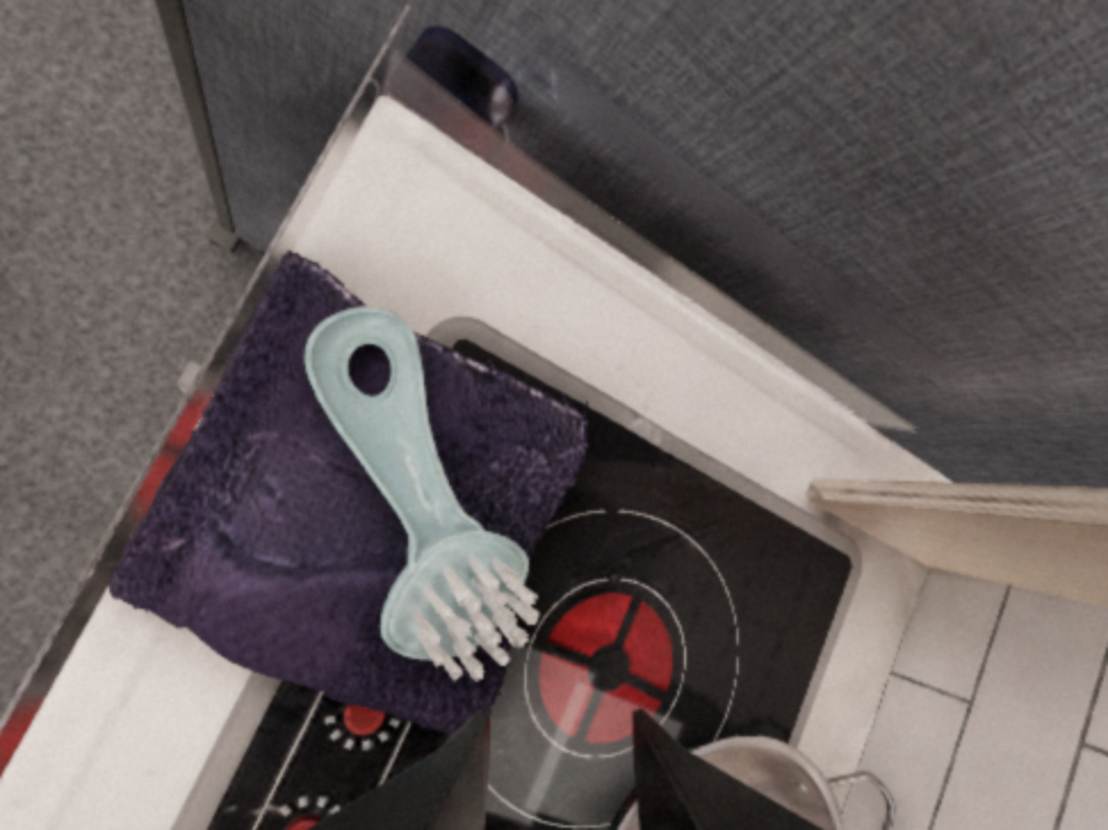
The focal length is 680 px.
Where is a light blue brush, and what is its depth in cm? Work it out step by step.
Pixel: (436, 580)
Endpoints: (371, 305), (478, 681)
Span in pixels = √((478 − 371)² + (681 − 305)²) = 391 px
True span ≈ 10.2 cm
Distance from the camera = focal length × true span / span in pixels = 680 × 10.2 / 391 = 17.7 cm
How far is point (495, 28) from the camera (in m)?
0.280
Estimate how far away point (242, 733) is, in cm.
19.0
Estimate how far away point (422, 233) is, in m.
0.213
